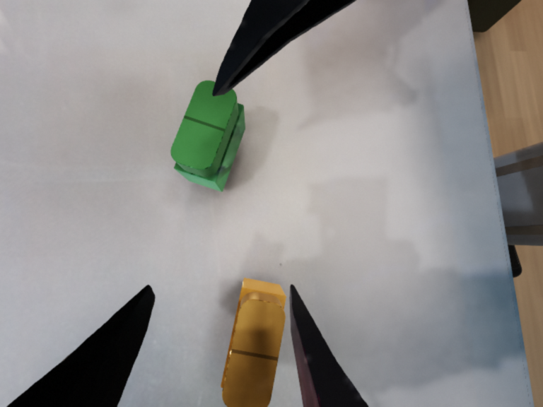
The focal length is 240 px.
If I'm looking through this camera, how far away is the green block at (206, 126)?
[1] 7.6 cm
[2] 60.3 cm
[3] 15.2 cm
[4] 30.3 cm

[3] 15.2 cm

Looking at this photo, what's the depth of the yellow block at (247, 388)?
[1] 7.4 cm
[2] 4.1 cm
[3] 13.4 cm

[3] 13.4 cm

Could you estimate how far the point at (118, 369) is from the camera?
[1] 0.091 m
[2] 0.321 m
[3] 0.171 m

[1] 0.091 m

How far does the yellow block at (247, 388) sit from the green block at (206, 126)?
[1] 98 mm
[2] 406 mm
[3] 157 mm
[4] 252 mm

[3] 157 mm

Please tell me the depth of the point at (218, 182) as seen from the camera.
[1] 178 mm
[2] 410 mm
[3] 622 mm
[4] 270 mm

[1] 178 mm

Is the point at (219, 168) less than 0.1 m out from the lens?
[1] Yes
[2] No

[2] No

